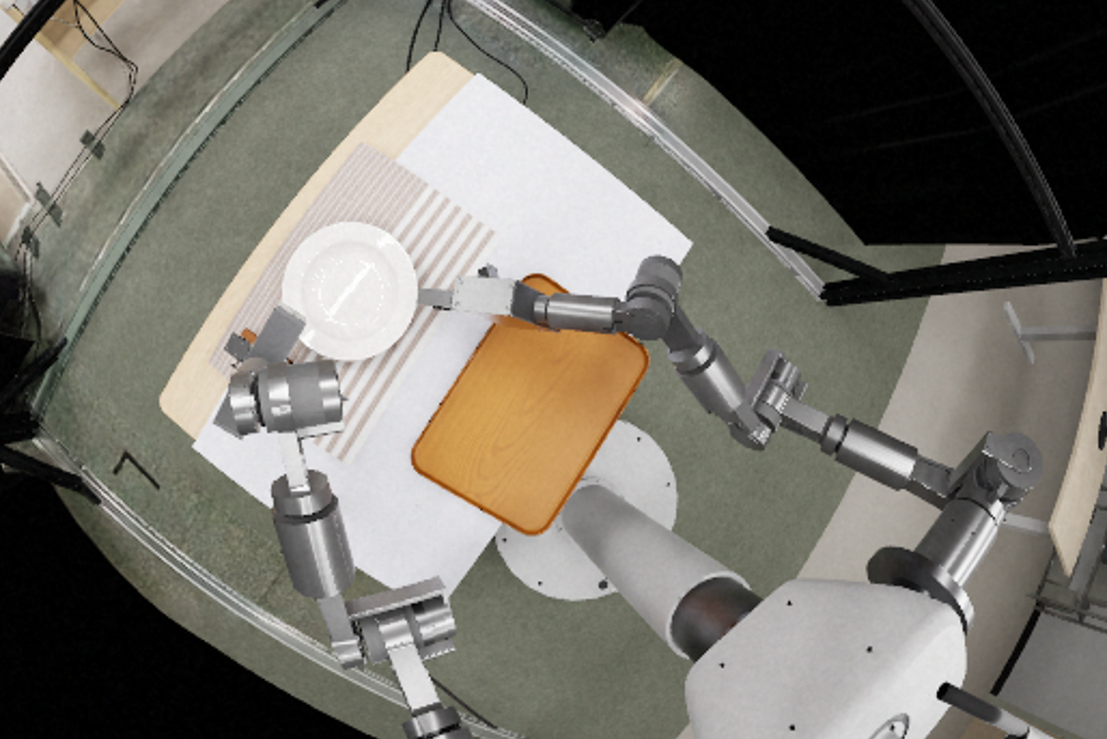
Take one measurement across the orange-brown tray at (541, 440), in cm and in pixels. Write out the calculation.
Physical size: about 26.6 cm
Edges: (464, 366), (598, 451)
Size in pixels = sqrt((598 - 464)^2 + (451 - 366)^2) = 159 px
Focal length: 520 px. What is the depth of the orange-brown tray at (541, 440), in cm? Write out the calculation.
Depth = focal length * physical size / size in pixels = 520 * 26.6 / 159 = 87.0 cm
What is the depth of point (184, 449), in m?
1.270
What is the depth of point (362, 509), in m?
0.767
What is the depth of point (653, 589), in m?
0.756
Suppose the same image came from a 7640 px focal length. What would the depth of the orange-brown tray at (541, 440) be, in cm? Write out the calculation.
Depth = focal length * physical size / size in pixels = 7640 * 26.6 / 159 = 1278.1 cm
